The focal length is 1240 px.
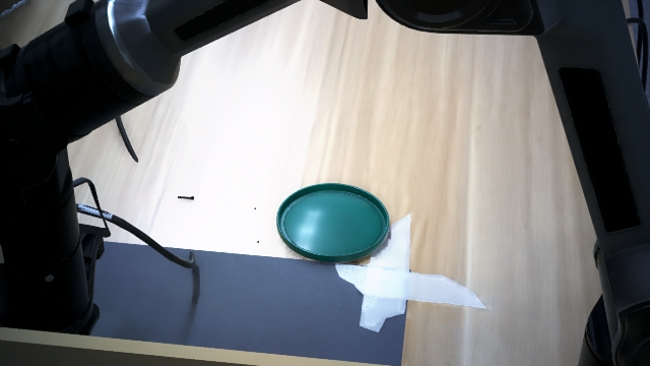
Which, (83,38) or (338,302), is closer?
(83,38)

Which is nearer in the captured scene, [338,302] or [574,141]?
[574,141]

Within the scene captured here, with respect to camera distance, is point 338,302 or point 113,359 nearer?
point 113,359

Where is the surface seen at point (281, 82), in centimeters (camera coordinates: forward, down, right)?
(112.9, -9.1, -3.9)

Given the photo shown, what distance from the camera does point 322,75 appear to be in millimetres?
1140

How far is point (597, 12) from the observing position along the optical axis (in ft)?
1.947

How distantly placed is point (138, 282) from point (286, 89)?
0.271 metres

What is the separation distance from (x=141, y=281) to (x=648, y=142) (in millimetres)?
427

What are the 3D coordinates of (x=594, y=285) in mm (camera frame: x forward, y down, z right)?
(938, 77, 204)

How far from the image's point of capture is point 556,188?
102.4 cm

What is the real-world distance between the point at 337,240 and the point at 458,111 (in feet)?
0.682

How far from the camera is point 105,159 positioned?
1040 mm

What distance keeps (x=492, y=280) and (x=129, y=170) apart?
1.030 ft

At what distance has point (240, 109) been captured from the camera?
1097 mm

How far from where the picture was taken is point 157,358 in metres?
0.290

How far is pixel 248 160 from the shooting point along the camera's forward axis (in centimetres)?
104.3

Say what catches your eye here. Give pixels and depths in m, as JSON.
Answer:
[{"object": "green lid", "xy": [347, 229], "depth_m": 0.972}]

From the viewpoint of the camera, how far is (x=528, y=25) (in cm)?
57.1
